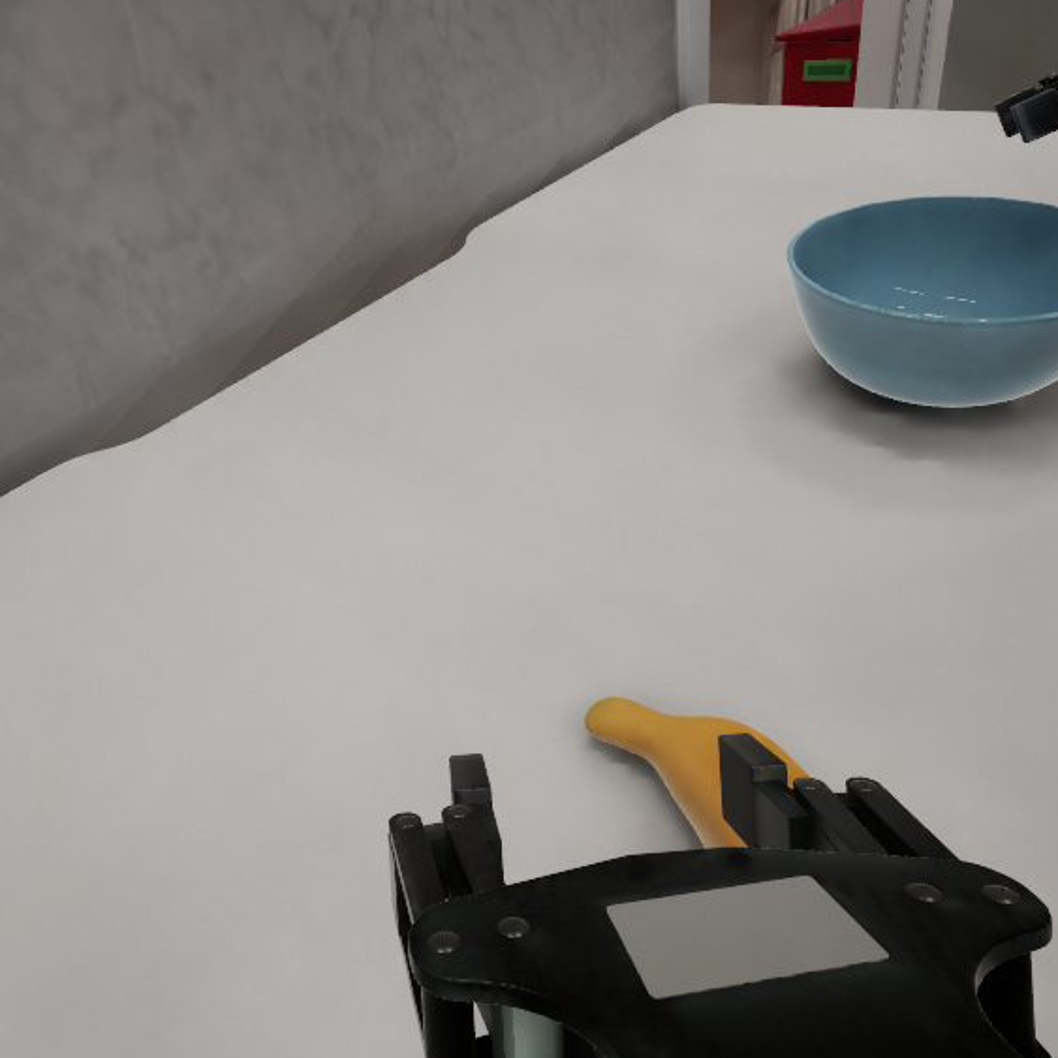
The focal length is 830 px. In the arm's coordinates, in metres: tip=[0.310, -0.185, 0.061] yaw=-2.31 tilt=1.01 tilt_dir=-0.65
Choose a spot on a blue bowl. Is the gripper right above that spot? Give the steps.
Blue bowl: at (1026, 324)
Where the gripper would land: (621, 983)
Gap right in the image ~ 0.223 m
Gap up in the image ~ 0.186 m
Image right, in the arm's axes = (cos(yaw), sin(yaw)) = (cos(-2.31), sin(-2.31)) = (-0.674, -0.739)
Image up, in the arm's axes = (-sin(yaw), cos(yaw)) = (0.739, -0.674)
Move = gap right * image right + gap up * image up = 0.223 * (-0.674, -0.739) + 0.186 * (0.739, -0.674) = (-0.013, -0.290) m
Goal = tip + move = (0.310, -0.185) + (-0.013, -0.290) = (0.297, -0.475) m
Length of the move = sqrt((-0.013)**2 + (-0.290)**2) = 0.290 m
Lined up (within 0.02 m)? 0.290 >= 0.02, so no
